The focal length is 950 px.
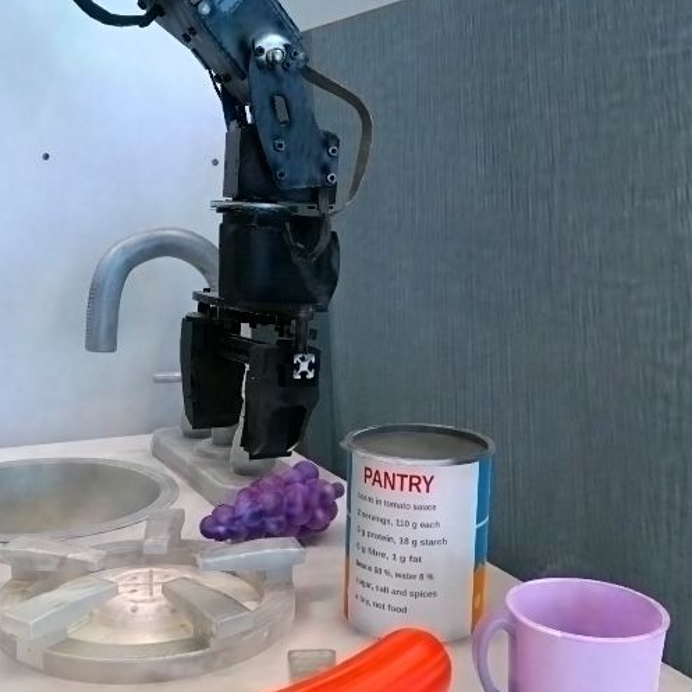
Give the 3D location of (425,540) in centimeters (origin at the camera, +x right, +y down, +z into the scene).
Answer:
(3.2, 8.0, 38.8)

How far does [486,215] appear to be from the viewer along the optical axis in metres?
0.548

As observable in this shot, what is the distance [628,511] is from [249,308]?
216 millimetres

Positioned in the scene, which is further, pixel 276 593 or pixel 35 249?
pixel 35 249

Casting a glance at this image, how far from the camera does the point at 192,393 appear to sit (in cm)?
45.3

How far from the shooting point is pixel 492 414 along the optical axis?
22.25 inches

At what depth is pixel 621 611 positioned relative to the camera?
0.331m

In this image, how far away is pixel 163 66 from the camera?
0.693m

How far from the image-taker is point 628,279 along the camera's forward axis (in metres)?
0.455

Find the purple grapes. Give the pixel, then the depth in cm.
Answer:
(305,497), 49.7 cm

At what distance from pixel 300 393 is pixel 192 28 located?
0.159m

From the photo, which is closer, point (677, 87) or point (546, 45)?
point (677, 87)

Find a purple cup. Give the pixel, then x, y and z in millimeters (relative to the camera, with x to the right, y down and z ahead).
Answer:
(565, 656), at (68, 95, 292)

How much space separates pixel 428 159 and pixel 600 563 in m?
0.264

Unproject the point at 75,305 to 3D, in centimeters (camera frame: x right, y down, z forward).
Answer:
(-19.6, -2.9, 68.9)

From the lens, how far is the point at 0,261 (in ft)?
2.164

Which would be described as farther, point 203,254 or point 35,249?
point 35,249

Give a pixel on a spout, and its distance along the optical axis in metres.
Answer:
(103, 284), 0.568 metres

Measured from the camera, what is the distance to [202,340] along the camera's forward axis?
45.3 centimetres

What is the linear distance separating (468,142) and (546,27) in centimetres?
8.8
